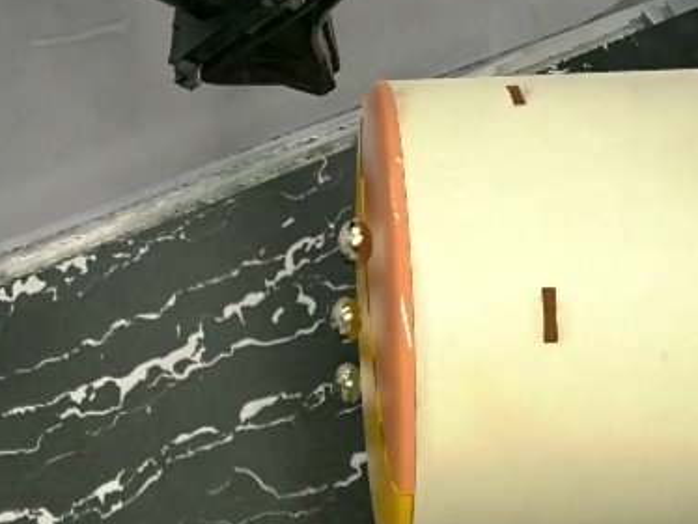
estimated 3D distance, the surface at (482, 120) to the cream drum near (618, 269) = 9.1 centimetres
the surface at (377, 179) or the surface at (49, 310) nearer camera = the surface at (377, 179)
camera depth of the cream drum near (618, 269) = 51.8 centimetres
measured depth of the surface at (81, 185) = 84.9 centimetres
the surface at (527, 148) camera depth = 54.2 centimetres
